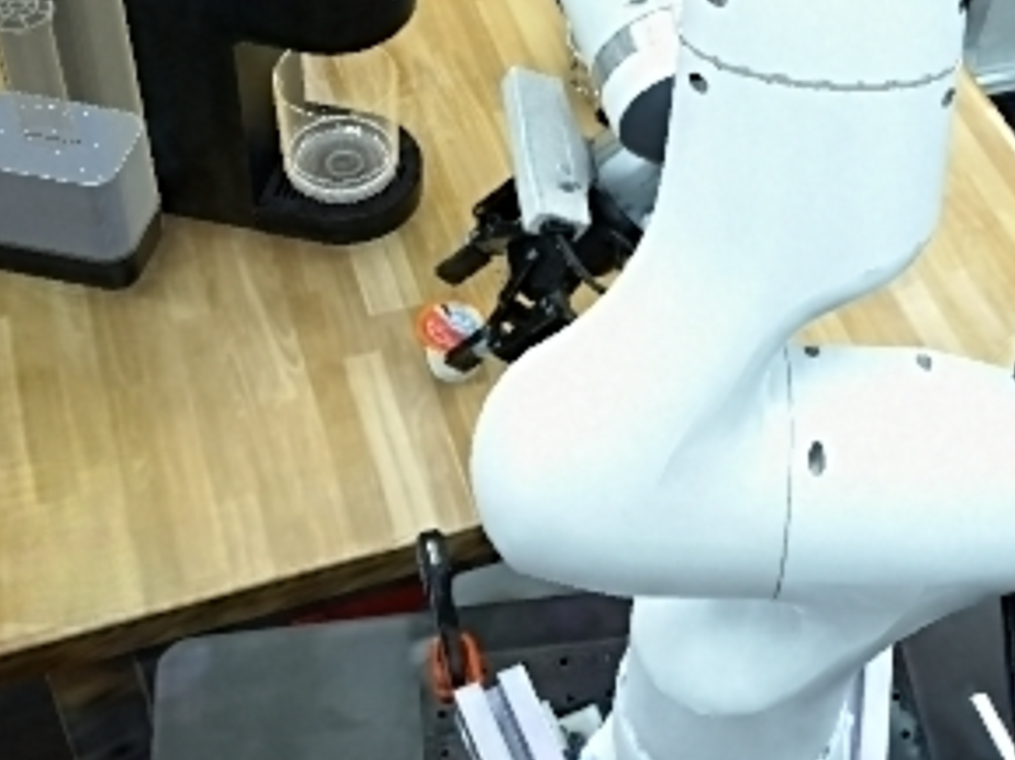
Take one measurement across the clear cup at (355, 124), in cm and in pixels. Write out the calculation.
Actual span ≈ 8.6 cm
Endpoints: (280, 130), (398, 121)
Span in pixels = √((398 − 280)² + (130 − 121)²) = 118 px
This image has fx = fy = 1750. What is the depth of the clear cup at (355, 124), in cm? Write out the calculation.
Distance from the camera = focal length × actual span / span in pixels = 1750 × 8.6 / 118 = 127.5 cm
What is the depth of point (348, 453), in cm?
120.6
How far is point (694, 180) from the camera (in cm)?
66.1
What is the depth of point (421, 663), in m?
1.092
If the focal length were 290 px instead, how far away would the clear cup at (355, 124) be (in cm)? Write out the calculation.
Distance from the camera = focal length × actual span / span in pixels = 290 × 8.6 / 118 = 21.1 cm
